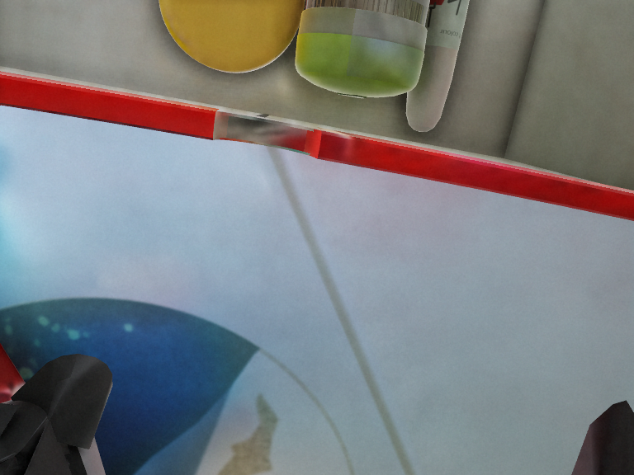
How far is the spot at pixel (x=610, y=95) from the end effector fingertips? -> 4.9 inches
how much further forward from fingertips to the spot at pixel (x=16, y=85) -> 1.2 inches
What lateral and vertical jog brings the TCP onto the line toward the spot at pixel (x=16, y=85)? -> left: 2.5 inches and up: 2.2 inches
